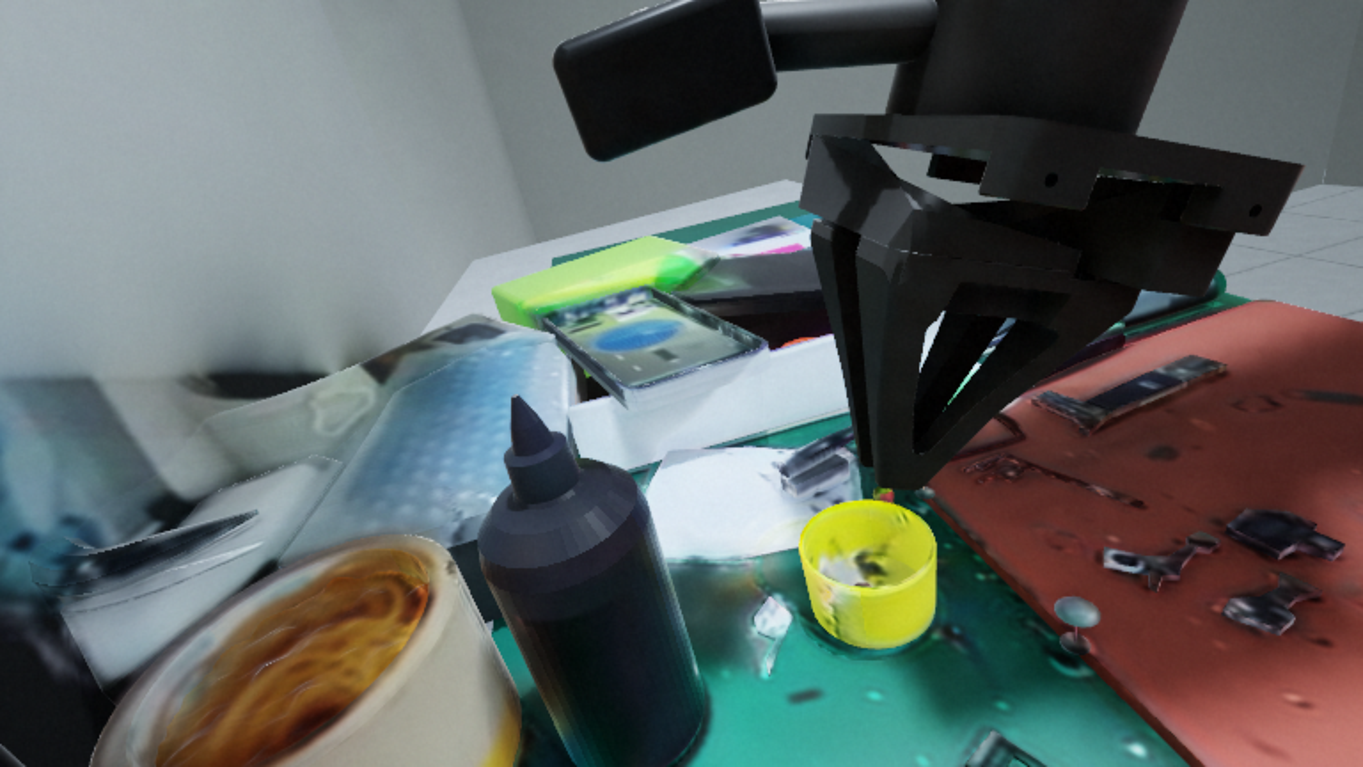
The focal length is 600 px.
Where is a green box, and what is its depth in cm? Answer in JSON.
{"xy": [558, 288], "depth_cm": 42.8}
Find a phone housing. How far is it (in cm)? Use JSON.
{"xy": [650, 348], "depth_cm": 31.6}
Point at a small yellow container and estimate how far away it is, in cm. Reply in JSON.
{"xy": [907, 583], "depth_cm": 16.7}
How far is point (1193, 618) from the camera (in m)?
0.16
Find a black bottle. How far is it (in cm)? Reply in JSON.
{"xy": [551, 585], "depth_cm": 13.0}
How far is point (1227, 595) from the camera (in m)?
0.17
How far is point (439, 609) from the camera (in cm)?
15.5
